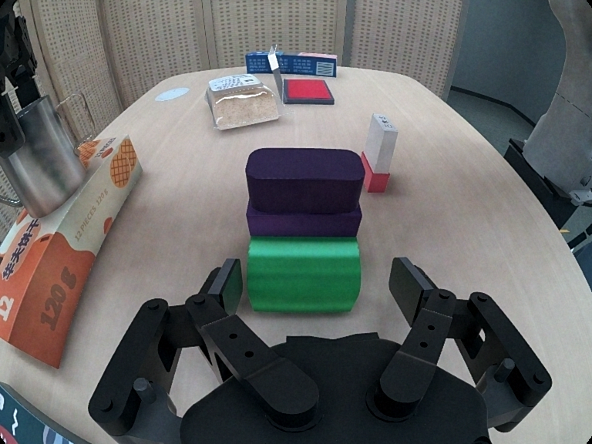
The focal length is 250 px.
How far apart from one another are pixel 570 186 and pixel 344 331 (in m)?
0.456

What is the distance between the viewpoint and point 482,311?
0.077 meters

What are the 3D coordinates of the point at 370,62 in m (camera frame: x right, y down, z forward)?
(0.300, -0.645, 0.844)

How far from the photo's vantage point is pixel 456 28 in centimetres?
67.3

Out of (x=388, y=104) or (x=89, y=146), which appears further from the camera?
(x=388, y=104)

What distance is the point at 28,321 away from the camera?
8.6cm

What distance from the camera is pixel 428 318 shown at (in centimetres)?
7.2

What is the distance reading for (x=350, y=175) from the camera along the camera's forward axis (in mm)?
117

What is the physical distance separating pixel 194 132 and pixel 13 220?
658 millimetres

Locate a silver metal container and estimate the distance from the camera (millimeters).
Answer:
(50,187), 126 millimeters

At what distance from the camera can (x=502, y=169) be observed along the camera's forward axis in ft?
0.912

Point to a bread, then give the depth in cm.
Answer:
(243, 105), 29.2 cm

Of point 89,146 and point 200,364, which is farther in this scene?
point 89,146

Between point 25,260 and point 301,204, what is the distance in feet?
0.658

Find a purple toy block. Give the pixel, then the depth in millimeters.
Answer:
[321,174], 117 millimeters

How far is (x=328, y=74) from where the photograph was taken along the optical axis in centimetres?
49.4

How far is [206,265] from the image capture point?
0.174m

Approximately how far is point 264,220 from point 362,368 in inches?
3.56

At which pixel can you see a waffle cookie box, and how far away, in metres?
[29, 262], 0.103 metres

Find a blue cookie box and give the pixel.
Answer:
(309, 68)

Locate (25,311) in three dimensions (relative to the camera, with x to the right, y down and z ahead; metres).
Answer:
(-0.172, 0.057, 0.086)

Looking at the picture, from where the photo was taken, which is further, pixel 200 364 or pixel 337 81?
pixel 337 81
